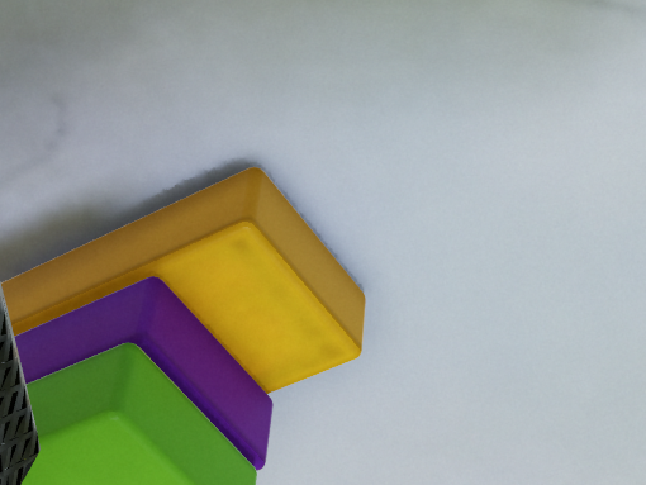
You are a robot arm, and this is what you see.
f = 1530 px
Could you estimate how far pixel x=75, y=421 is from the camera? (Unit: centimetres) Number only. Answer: 19
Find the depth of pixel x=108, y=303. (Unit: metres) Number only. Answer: 0.21
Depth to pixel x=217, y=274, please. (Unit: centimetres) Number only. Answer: 21
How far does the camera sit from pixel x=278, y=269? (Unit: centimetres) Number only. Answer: 20
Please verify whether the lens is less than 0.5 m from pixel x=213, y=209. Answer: Yes
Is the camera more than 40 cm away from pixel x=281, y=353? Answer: No
